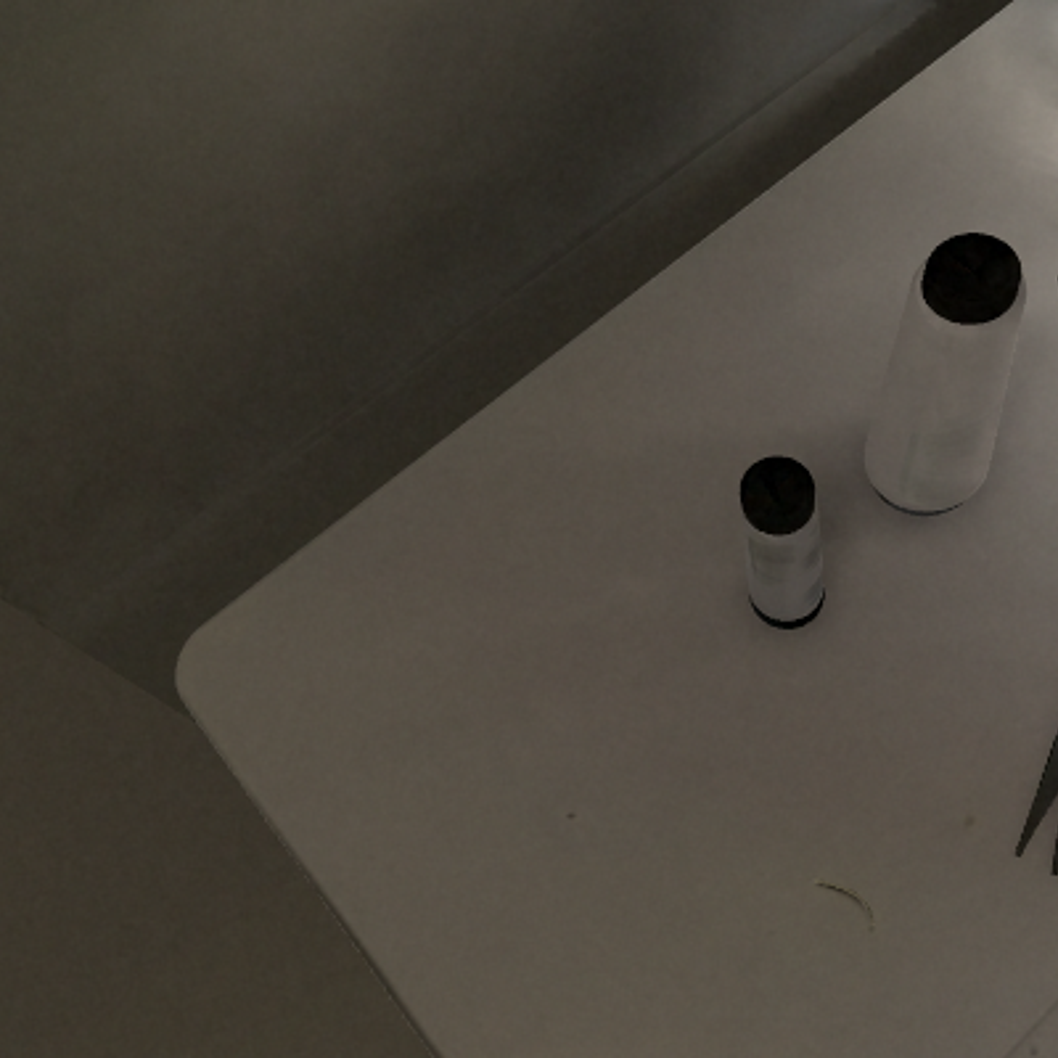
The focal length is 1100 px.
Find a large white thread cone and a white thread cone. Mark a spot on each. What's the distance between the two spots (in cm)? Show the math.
Large white thread cone: at (979, 329), depth: about 50.0 cm
White thread cone: at (792, 498), depth: about 51.4 cm
Offset in the image plane: about 11.3 cm
Depth offset = 51.4 - 50.0 = 1.4 cm
Straight-line distance = sqrt(offset in the image plane^2 + depth offset^2) = sqrt(11.3^2 + 1.4^2) = 11.4 cm
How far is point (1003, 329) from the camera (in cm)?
50.4
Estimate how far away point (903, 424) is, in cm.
57.6
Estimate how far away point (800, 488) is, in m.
0.515
